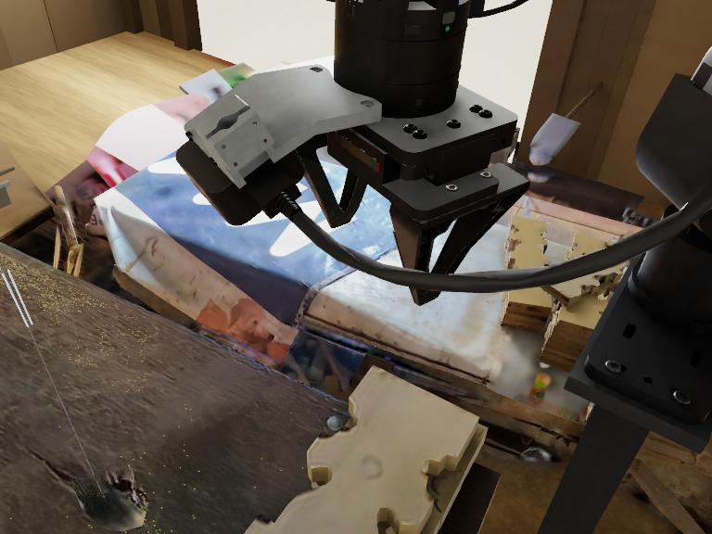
Straight-line distance, the notched strip at [527, 228] to the spot at pixel [558, 22]: 78.9cm.
Straight-line distance, the spot at pixel [684, 24] to the spot at pixel [281, 532]: 160.0cm.
Straight-line distance, the spot at pixel [390, 146] to the spot at pixel [411, 394]: 14.3cm.
Straight-line distance, the spot at pixel [282, 464] to the spot at pixel [586, 349]: 20.3cm.
Comparing how far the spot at pixel [282, 464] and the notched strip at [527, 228] are from the camera, the nearer is the spot at pixel [282, 464].
The spot at pixel [390, 146] has a depth from the camera of 24.8cm.
The spot at pixel [411, 394] sits 32.8cm from the camera.
